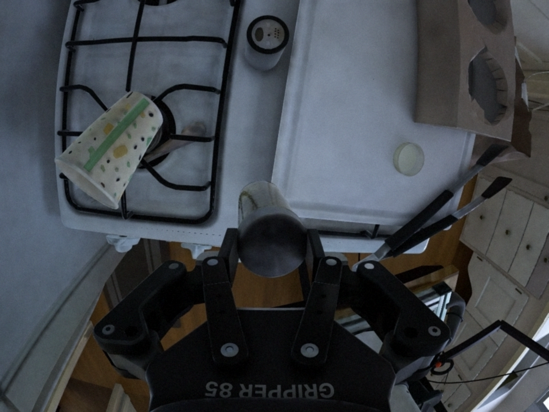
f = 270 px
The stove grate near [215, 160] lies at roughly 318 mm from the camera.
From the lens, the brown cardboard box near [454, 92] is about 210 mm away.
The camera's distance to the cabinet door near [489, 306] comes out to 1203 mm.
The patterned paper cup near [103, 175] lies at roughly 209 mm from the camera.
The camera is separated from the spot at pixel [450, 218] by 333 mm.
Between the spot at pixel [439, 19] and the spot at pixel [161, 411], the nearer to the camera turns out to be the spot at pixel [161, 411].
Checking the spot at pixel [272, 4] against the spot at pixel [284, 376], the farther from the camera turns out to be the spot at pixel [272, 4].
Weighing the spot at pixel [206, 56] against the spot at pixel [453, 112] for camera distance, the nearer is the spot at pixel [453, 112].
